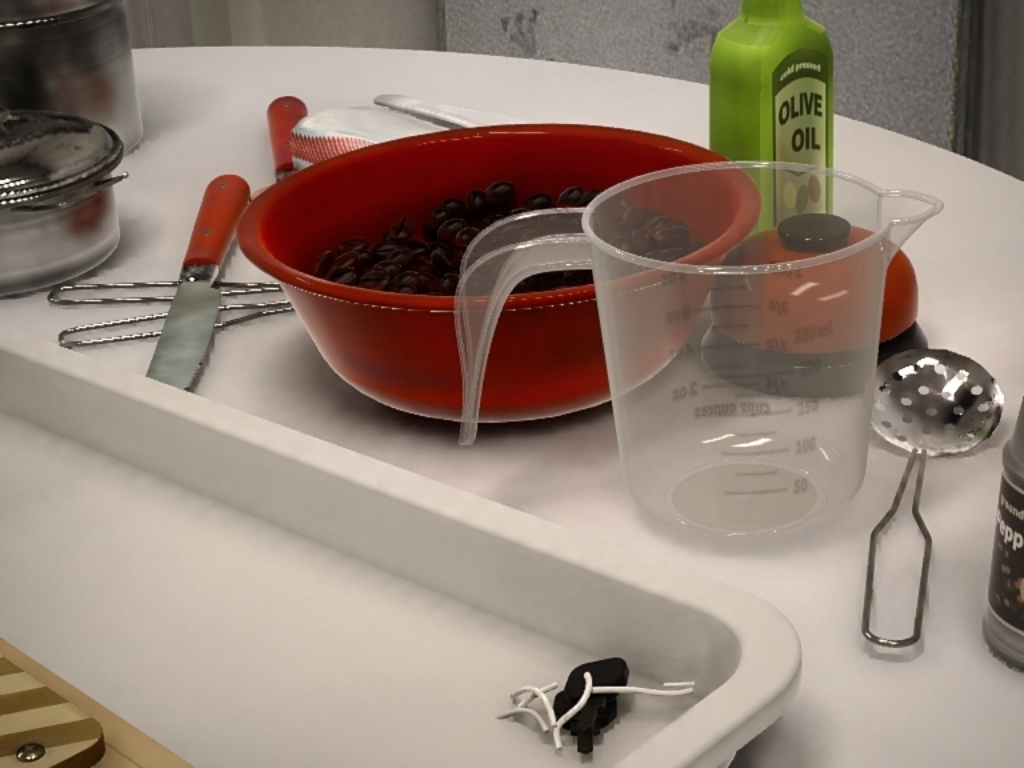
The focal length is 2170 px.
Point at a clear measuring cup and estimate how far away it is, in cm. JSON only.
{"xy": [724, 392], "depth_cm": 55.4}
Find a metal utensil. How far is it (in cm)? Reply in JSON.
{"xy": [119, 286], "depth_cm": 78.3}
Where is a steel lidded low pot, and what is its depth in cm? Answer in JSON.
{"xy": [74, 231], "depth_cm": 78.8}
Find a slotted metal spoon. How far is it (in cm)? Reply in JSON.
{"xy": [971, 416], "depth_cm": 63.7}
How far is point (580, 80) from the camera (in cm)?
98.5
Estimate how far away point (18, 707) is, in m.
0.460
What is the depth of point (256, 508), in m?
0.600
